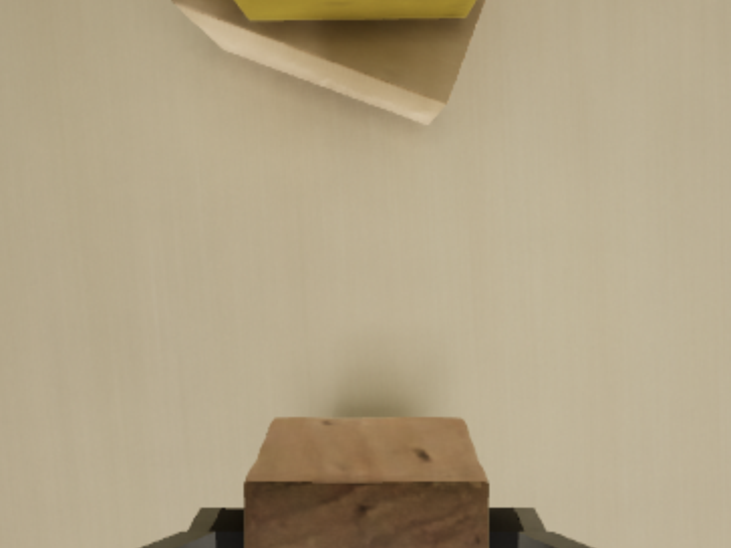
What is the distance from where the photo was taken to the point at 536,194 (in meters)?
0.311

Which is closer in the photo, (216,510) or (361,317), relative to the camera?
(216,510)

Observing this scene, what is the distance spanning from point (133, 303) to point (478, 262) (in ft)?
0.425

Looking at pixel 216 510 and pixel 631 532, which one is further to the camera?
pixel 631 532

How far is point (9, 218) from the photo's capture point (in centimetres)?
31.4

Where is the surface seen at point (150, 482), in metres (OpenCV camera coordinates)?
(-0.082, 0.080, 0.324)

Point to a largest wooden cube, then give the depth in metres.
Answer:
(361,55), 0.228 metres

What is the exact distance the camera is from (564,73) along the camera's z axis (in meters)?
0.307

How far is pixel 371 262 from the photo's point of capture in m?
0.315

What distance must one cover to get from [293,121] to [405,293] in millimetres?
76

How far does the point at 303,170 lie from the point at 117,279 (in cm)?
8.0

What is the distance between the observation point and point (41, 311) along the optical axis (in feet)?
1.042

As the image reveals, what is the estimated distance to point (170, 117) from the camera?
31.0 centimetres

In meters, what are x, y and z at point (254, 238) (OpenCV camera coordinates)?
(-0.041, -0.013, 0.314)

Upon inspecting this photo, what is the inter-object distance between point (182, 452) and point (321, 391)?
0.058 meters

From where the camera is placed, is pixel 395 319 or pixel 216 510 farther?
pixel 395 319

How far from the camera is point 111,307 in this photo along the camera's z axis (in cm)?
31.7

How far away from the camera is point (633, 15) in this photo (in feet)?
0.999
